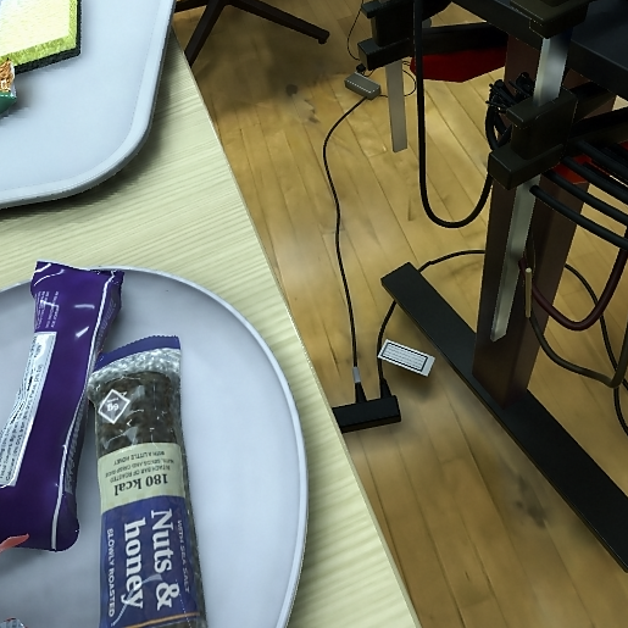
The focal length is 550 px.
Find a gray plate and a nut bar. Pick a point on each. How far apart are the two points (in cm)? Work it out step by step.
Gray plate: at (260, 585), depth ≈ 21.8 cm
Nut bar: at (134, 517), depth ≈ 22.3 cm
Difference across the image ≈ 5.7 cm
Depth difference = 22.3 - 21.8 = 0.5 cm
Distance = sqrt(difference across the image^2 + depth difference^2) = sqrt(5.7^2 + 0.5^2) = 5.7 cm
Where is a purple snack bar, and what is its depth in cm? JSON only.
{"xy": [65, 342], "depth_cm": 26.8}
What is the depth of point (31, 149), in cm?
41.8
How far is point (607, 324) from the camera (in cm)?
103.2
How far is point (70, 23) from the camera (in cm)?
48.6
